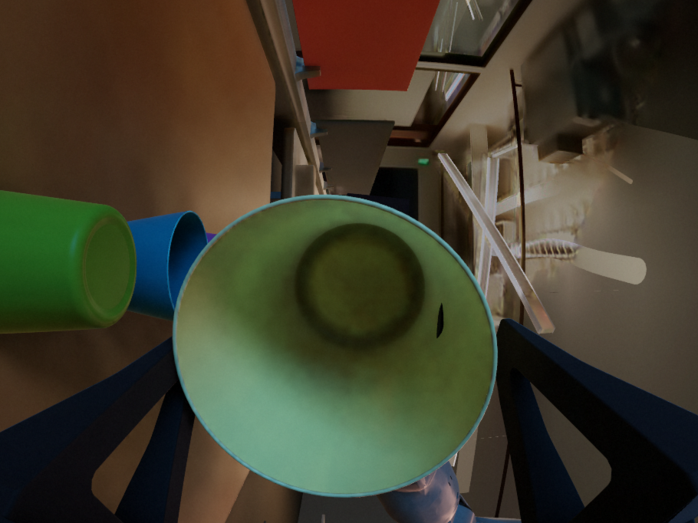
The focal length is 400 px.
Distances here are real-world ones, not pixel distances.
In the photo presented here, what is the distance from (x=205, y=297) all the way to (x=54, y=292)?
0.081 metres

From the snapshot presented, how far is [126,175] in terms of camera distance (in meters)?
0.304

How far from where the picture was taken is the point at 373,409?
5.11 inches

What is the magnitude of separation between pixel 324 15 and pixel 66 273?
851 millimetres

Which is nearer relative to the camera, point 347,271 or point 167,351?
point 167,351

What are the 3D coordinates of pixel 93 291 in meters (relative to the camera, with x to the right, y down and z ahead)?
(-0.106, 0.013, 0.142)

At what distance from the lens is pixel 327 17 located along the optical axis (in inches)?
30.68

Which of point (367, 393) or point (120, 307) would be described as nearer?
point (367, 393)

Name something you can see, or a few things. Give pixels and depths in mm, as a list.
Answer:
- green plastic cup (4, 232): 124 mm
- pale yellow plastic cup (270, 383): 129 mm

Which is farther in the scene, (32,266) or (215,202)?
(215,202)

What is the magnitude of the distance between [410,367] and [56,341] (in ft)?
0.747

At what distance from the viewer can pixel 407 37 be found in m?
0.857

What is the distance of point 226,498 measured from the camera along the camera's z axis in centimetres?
56.8

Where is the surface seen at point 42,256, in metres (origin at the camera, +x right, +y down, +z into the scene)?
(-0.121, -0.001, 0.126)

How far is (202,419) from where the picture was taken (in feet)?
0.311

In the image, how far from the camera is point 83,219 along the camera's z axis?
136 millimetres

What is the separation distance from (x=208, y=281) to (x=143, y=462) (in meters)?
0.054

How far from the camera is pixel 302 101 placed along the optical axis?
1.231 m
